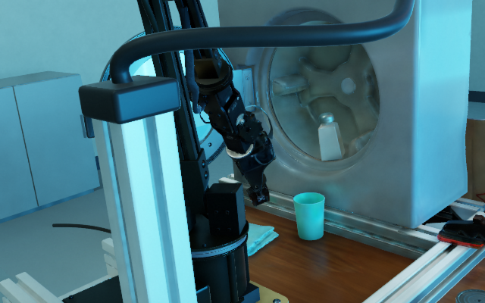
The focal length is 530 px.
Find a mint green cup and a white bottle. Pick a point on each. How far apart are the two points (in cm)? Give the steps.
Mint green cup: at (308, 228), depth ≈ 82.8 cm
White bottle: at (328, 143), depth ≈ 87.3 cm
Offset in the image plane ≈ 13.9 cm
Depth offset = 87.3 − 82.8 = 4.5 cm
Total distance = √(offset in the image plane² + depth offset²) = √(13.9² + 4.5²) = 14.6 cm
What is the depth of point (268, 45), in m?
0.29
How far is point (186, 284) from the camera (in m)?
0.35
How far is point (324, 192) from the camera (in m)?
0.85
